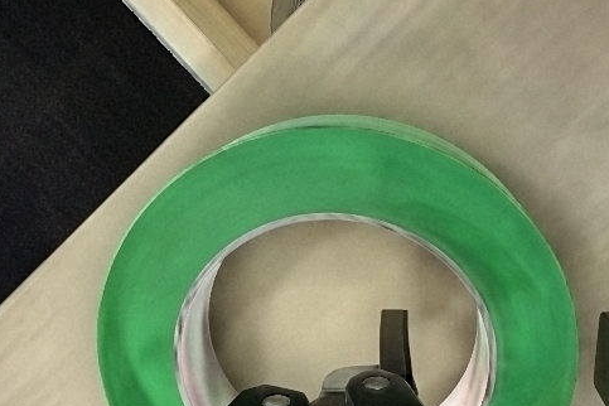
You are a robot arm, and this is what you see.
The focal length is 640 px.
By how much should the gripper move forward to bring its tips level with pixel (46, 390), in m?
Answer: 0.013
need to line the fingers up with pixel (46, 390), which way, left or right?
Answer: left
